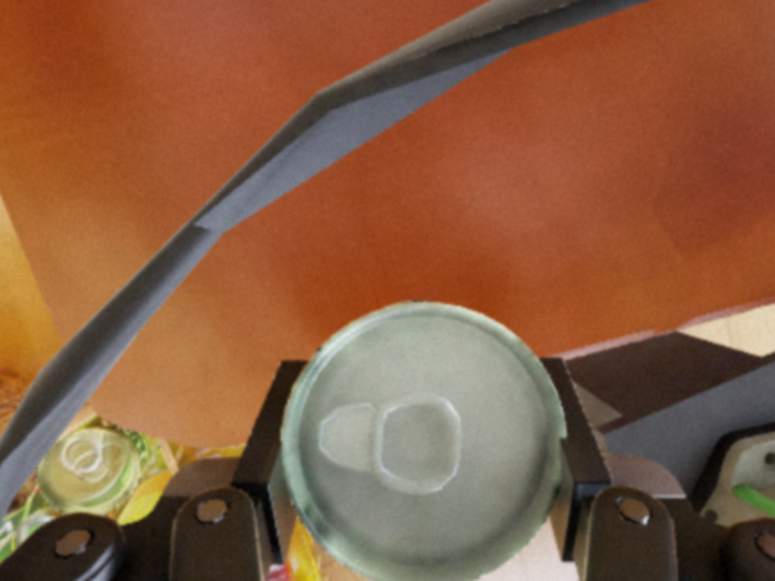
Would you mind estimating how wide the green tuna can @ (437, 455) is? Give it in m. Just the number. 0.053
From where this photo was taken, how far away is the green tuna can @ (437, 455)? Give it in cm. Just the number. 10.1
